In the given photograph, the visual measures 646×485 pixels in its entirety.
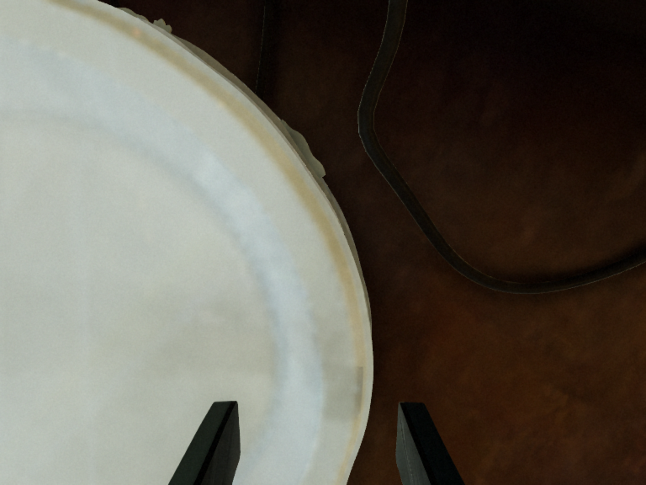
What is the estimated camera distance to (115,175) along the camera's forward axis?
10.2 cm

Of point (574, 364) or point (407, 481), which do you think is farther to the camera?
point (574, 364)

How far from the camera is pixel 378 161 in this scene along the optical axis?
8.0 centimetres

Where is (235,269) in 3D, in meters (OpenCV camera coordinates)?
(-0.034, 0.010, 0.108)

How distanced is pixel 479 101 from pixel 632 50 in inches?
2.45

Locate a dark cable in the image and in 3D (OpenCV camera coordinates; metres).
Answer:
(615,269), at (0.120, 0.011, 0.113)

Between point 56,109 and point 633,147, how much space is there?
22.5 centimetres

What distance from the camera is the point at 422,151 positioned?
131mm

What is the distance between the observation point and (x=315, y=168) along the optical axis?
0.324 ft

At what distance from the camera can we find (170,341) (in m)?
0.114

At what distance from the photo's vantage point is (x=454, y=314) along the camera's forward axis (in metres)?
0.127

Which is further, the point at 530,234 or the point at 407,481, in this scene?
the point at 530,234

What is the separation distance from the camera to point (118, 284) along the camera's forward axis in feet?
0.359

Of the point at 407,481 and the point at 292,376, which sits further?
the point at 292,376

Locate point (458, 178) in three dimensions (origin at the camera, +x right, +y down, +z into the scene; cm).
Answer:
(6.3, -3.0, 12.8)

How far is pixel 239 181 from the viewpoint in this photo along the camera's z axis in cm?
8.4

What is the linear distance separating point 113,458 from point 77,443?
0.017m

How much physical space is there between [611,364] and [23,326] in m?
0.245
